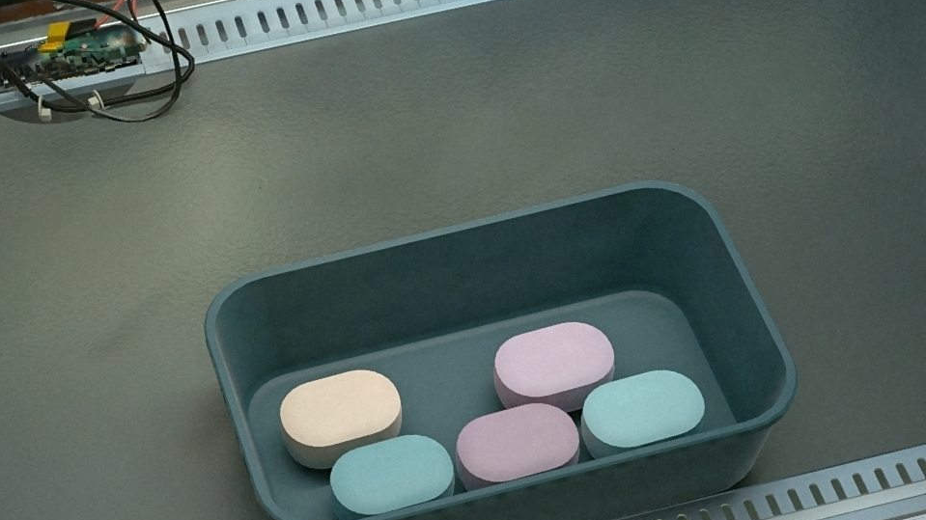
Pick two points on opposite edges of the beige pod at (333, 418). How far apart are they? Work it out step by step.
True size ~ 5.9 cm
Edges: (284, 441), (395, 389)
Size in the image = sqrt((395 - 284)**2 + (441 - 389)**2) = 123 px
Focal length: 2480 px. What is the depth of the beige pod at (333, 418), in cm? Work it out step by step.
Distance from the camera = focal length * true size / size in the image = 2480 * 5.9 / 123 = 119.0 cm
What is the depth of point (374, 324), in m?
1.225
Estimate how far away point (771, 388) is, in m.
1.157
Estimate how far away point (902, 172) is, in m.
1.300
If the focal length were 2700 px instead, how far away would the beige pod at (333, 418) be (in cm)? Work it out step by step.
Distance from the camera = focal length * true size / size in the image = 2700 * 5.9 / 123 = 129.5 cm
